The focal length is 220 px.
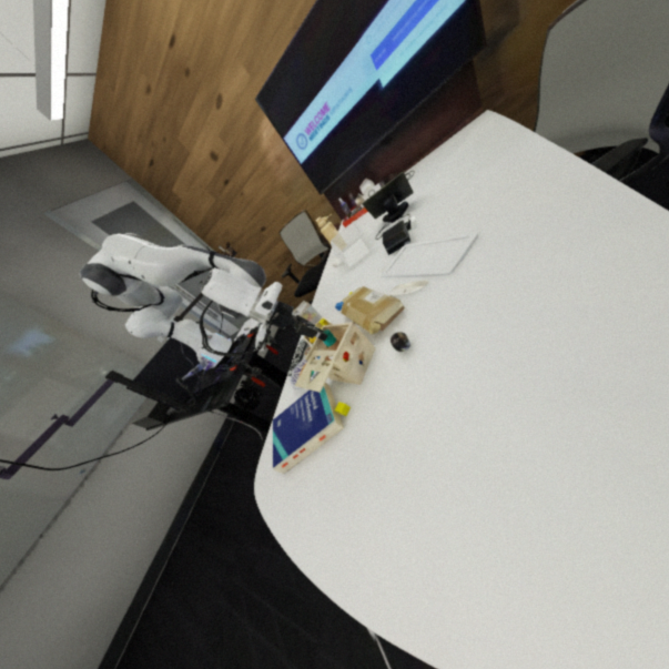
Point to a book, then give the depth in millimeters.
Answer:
[297,432], 647 millimeters

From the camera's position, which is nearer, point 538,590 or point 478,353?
point 538,590

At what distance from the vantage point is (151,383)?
1117 millimetres

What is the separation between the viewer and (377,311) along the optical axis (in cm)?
75.6

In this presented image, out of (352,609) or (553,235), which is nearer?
(352,609)

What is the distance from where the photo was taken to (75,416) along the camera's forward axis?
851 mm

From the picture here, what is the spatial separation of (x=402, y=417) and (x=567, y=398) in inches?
11.57

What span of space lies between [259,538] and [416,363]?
66.66 inches

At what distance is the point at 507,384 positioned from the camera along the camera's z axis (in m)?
0.428

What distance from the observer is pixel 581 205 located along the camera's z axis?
1.903ft

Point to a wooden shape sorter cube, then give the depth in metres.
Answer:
[346,341], 0.637 metres

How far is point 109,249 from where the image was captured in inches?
22.82

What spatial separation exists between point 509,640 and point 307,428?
488 mm

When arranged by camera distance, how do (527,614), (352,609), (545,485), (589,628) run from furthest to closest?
(352,609) → (545,485) → (527,614) → (589,628)

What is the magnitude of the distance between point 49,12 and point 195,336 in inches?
58.25

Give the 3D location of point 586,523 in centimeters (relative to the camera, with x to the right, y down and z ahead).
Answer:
(33.1, 24.9, 27.4)

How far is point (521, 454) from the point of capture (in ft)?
1.155

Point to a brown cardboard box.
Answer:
(373,304)

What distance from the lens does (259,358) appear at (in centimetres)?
118.1

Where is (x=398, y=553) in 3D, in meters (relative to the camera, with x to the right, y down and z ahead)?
(0.114, 0.388, 0.367)
